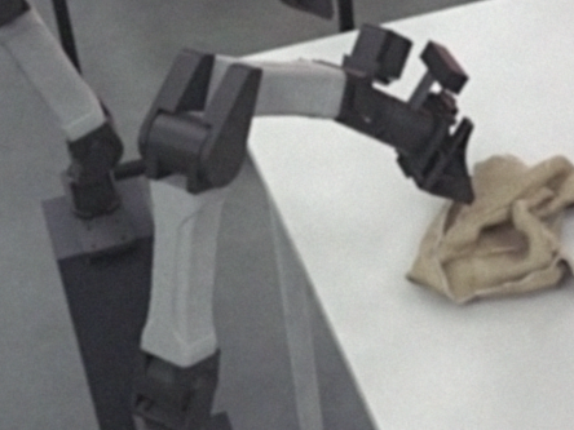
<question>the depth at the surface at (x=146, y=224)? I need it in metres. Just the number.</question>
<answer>2.01</answer>
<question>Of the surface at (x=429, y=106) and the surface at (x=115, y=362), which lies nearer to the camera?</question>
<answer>surface at (x=429, y=106)</answer>
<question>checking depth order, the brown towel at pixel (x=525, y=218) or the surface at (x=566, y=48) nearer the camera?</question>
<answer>brown towel at pixel (x=525, y=218)</answer>
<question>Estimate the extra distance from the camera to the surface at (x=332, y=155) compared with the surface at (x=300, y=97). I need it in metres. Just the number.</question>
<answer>0.51</answer>
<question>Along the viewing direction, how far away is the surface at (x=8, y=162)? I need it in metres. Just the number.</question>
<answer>3.57</answer>
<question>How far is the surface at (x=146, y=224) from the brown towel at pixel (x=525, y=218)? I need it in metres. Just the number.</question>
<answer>0.52</answer>
